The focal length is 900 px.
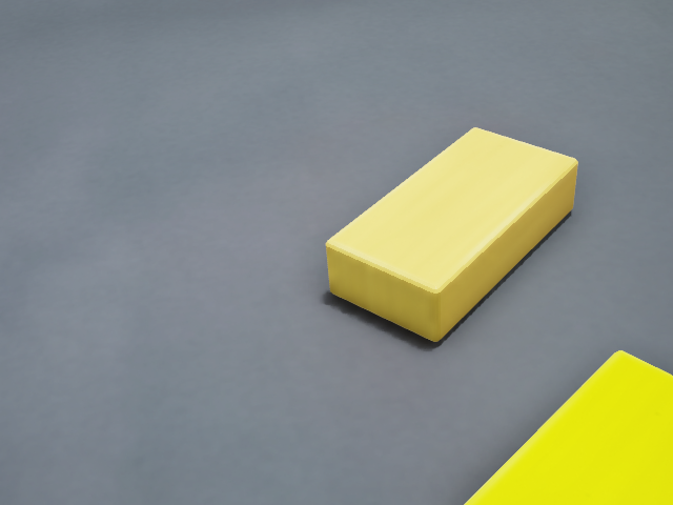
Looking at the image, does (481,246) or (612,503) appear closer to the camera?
(612,503)

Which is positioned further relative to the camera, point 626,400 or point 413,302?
point 413,302

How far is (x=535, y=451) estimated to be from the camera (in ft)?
0.484

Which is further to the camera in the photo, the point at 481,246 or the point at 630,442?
the point at 481,246

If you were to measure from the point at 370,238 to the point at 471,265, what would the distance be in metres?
0.023

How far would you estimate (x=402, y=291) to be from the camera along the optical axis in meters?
0.189

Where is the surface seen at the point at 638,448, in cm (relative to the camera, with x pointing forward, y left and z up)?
(14.7, -4.9, -3.2)

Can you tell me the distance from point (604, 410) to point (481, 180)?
0.075m

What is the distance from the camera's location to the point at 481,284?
0.648 ft

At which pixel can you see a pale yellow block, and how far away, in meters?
(463, 253), 0.191 meters

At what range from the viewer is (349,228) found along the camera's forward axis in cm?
20.1

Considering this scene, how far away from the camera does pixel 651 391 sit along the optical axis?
15.6 cm

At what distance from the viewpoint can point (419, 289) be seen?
18.5cm

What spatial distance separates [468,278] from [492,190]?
2.8cm

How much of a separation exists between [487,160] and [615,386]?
0.256 feet

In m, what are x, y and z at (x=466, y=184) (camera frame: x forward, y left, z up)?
(0.212, -0.031, 0.016)

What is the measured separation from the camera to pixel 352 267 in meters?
0.196

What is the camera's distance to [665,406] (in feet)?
0.503
